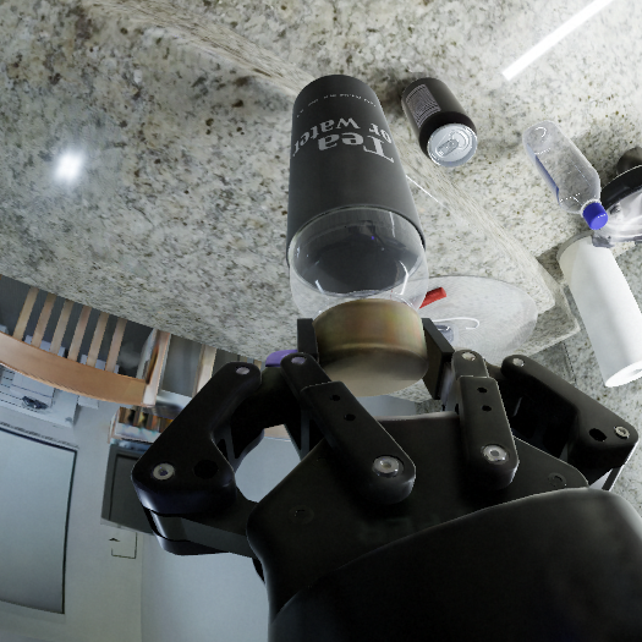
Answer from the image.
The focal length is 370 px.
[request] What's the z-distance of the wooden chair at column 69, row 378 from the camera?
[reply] Around 26.6 in
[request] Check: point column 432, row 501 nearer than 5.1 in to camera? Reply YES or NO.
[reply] YES
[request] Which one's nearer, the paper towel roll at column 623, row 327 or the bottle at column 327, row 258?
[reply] The bottle
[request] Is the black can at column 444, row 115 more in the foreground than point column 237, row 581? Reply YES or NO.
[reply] YES
